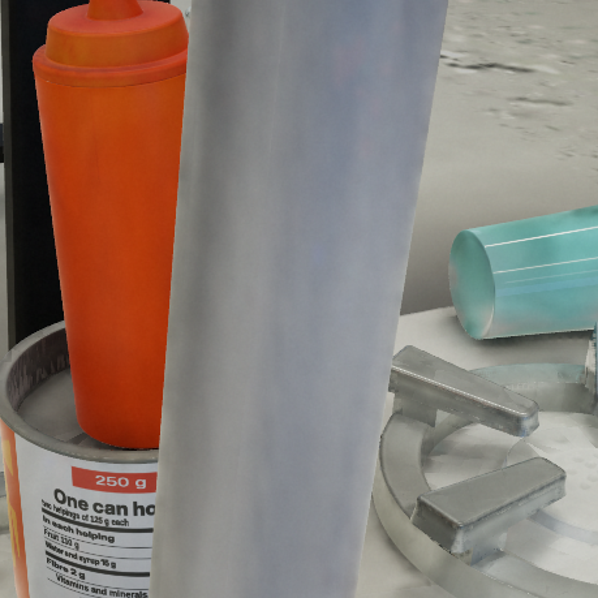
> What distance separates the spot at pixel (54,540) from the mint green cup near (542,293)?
about 243 millimetres
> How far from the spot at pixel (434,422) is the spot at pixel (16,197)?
about 323 millimetres
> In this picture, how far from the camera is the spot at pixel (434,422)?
about 453 millimetres
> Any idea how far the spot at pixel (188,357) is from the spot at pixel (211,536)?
about 21 millimetres
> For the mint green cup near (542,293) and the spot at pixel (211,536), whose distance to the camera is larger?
the mint green cup near (542,293)
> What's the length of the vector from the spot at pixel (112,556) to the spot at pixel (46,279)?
about 435 millimetres
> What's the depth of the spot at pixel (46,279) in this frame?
about 735 millimetres
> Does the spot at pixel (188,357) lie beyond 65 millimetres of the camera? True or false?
true
